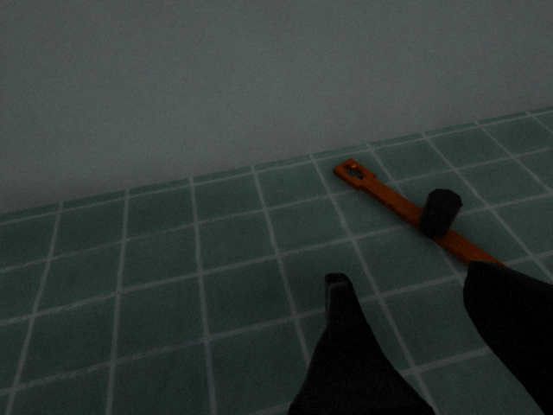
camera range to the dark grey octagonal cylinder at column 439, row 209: 7.2 inches
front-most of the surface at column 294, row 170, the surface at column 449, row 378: the surface at column 449, row 378
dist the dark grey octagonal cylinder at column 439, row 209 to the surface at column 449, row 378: 3.3 inches
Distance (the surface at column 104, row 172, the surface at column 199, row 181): 2.6 inches
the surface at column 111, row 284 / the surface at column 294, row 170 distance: 5.7 inches
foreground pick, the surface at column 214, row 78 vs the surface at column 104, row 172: the surface at column 214, row 78
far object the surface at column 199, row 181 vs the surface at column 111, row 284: the surface at column 199, row 181
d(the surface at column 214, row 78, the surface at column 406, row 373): 7.6 inches
